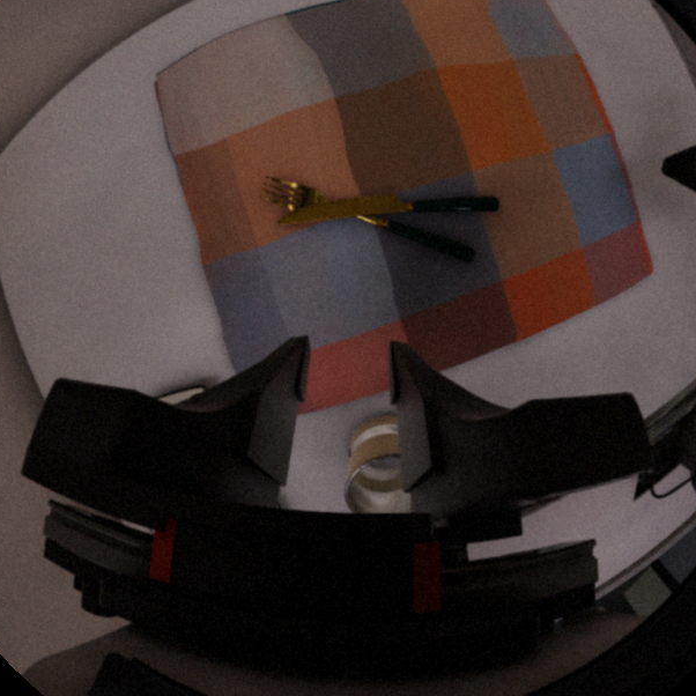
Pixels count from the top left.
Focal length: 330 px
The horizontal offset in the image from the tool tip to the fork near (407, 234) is 4.4 cm right.
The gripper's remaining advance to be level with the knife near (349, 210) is 15.4 cm.
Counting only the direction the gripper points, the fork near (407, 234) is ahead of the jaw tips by 14.2 cm.
